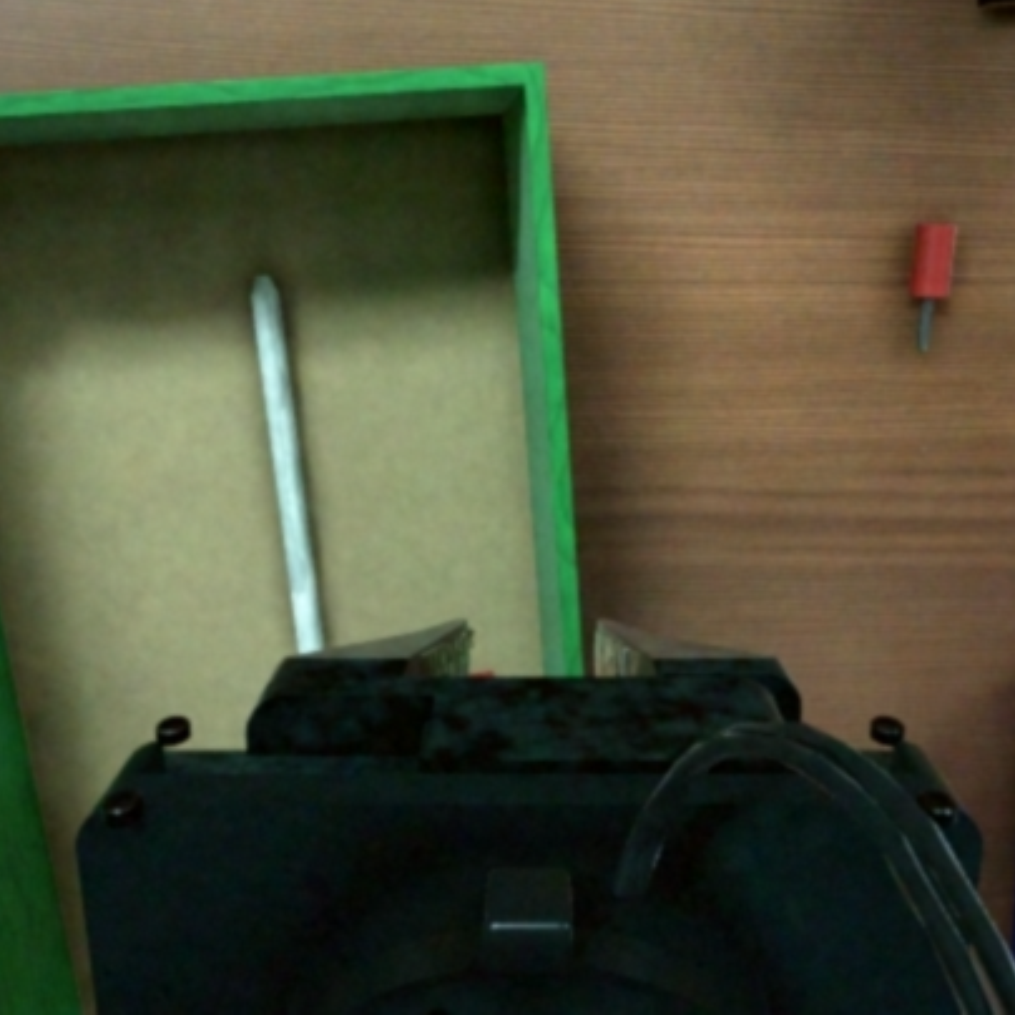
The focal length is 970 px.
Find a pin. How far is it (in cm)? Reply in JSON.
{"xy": [928, 267], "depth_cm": 32.6}
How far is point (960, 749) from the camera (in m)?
0.38
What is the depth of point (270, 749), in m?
0.13
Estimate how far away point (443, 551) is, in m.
0.34
